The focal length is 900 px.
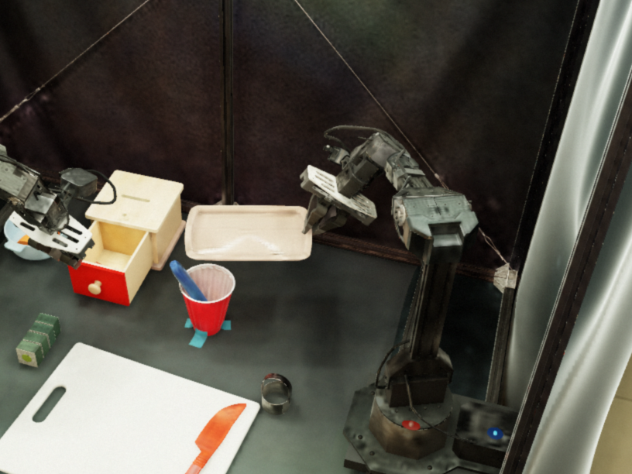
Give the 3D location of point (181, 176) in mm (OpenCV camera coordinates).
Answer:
(-280, -127, 1883)

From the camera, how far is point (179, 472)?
1.436 m

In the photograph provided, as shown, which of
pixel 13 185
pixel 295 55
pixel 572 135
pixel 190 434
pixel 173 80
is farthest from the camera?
pixel 173 80

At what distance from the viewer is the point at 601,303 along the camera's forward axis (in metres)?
0.842

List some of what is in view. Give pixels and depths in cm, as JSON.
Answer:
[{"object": "wooden box", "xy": [154, 206], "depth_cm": 175.7}, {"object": "white cutting board", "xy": [93, 429], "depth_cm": 148.8}, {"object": "tray", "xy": [221, 231], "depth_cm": 161.7}, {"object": "small round metallic ring", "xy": [276, 385], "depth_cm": 156.3}, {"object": "red container", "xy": [202, 321], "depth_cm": 162.4}, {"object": "red knife", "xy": [221, 418], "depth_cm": 151.5}]

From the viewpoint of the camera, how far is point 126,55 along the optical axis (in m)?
1.721

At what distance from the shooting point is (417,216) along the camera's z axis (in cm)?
120.3

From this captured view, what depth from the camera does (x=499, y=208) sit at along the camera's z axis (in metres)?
1.715

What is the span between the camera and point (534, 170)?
1.607 metres

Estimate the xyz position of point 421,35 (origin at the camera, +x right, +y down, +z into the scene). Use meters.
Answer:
(0.180, -0.343, 1.527)

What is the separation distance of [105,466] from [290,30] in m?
0.796

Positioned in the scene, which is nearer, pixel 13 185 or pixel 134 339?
pixel 13 185

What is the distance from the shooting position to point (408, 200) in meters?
1.231

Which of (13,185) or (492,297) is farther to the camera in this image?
(492,297)

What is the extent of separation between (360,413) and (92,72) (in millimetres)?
844

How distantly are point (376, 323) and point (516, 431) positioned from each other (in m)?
0.783

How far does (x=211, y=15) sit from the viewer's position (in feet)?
5.292

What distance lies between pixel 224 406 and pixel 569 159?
69.9 cm
